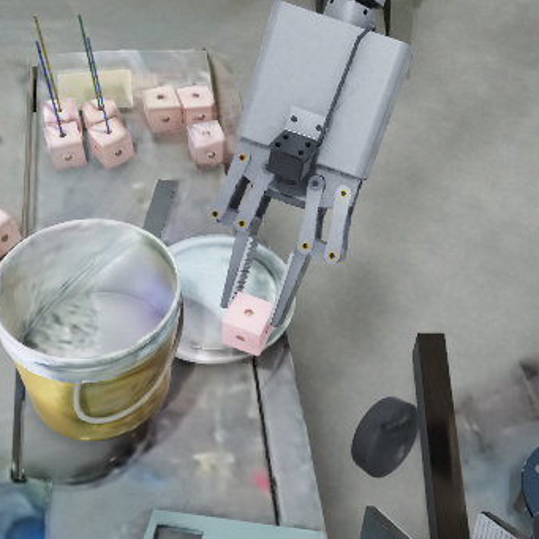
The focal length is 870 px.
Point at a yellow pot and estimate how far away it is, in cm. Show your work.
Location: (52, 275)
Edge pixels: (51, 226), (148, 420)
Size in pixels = √((148 − 51)² + (420 − 226)²) = 217 px
Real size ≈ 15.8 cm
Distance from the camera = focal length × real size ÷ size in pixels = 870 × 15.8 ÷ 217 = 63.3 cm
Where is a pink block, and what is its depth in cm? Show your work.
Location: (253, 321)
Edge pixels: (238, 349), (257, 297)
Size in pixels = √((257 − 238)² + (349 − 297)²) = 55 px
Real size ≈ 4.0 cm
Distance from the camera = focal length × real size ÷ size in pixels = 870 × 4.0 ÷ 55 = 63.3 cm
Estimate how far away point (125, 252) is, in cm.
64.5
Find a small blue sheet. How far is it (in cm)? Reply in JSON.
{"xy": [0, 535], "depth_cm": 61.0}
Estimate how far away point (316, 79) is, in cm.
58.8
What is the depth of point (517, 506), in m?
1.215
